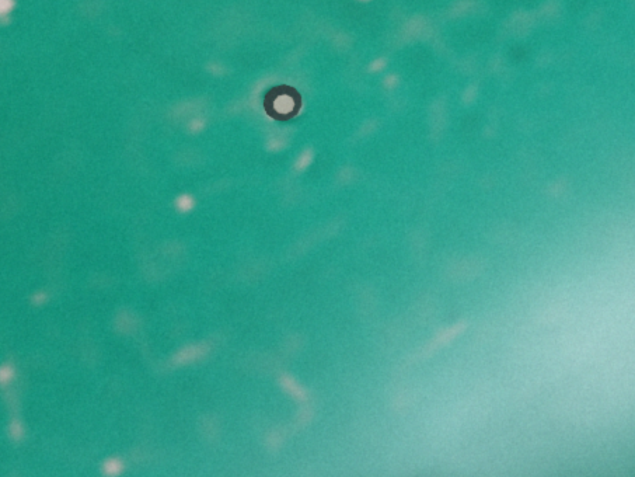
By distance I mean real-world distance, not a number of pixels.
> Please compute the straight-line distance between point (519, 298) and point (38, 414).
Going straight from point (519, 298) to point (38, 414) covers 4 inches.
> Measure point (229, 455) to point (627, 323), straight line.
In the real scene, point (229, 455) and point (627, 323) are separated by 3 inches, point to point.
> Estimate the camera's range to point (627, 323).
Along the camera's viewing axis, point (627, 323) is 6 inches out.
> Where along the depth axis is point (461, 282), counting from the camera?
Looking through the camera, point (461, 282) is about 6 inches away.
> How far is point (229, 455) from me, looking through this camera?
The camera is separated from point (229, 455) by 6 inches.
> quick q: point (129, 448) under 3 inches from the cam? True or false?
false
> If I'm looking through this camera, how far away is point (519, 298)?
From the lens, point (519, 298) is about 6 inches away.
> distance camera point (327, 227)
The camera is separated from point (327, 227) by 6 inches.
